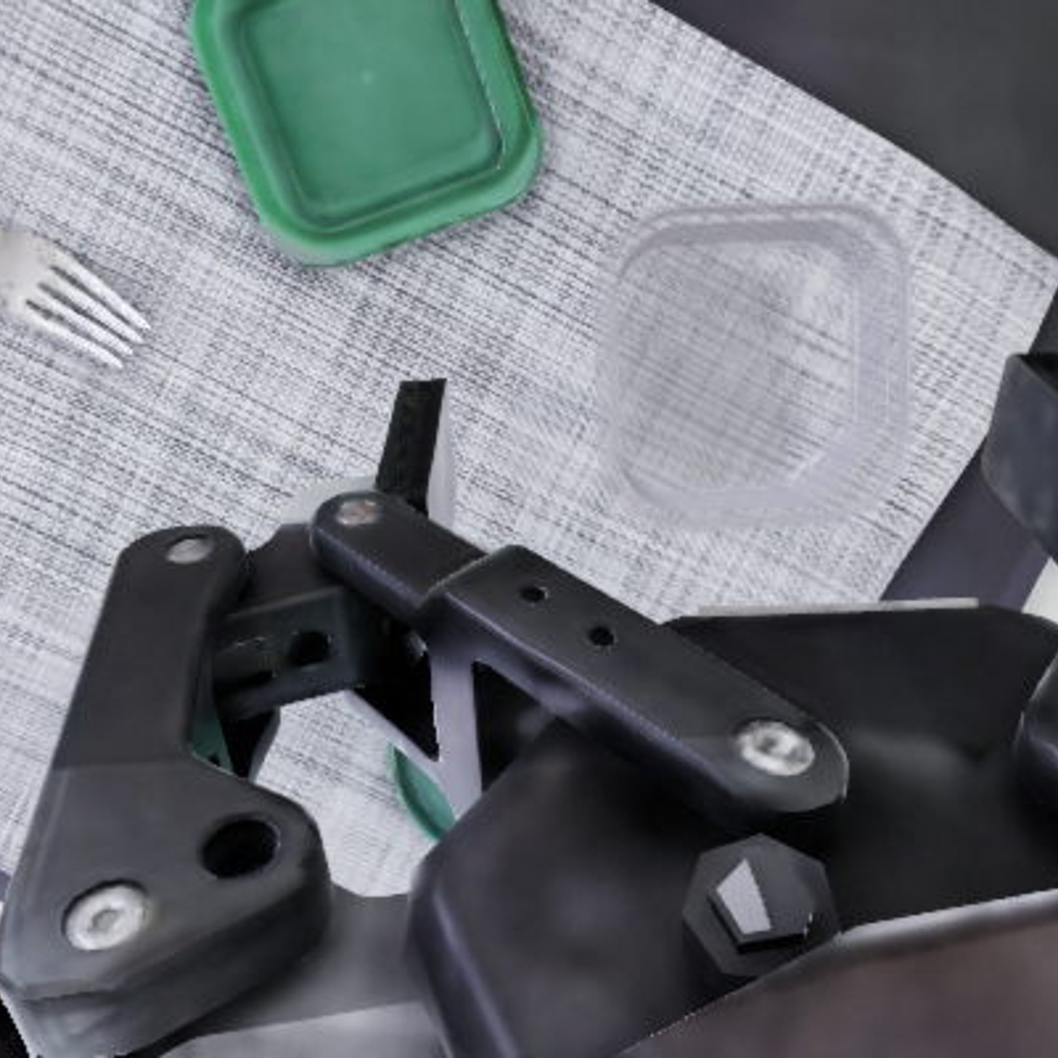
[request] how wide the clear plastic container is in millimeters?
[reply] 92 millimeters
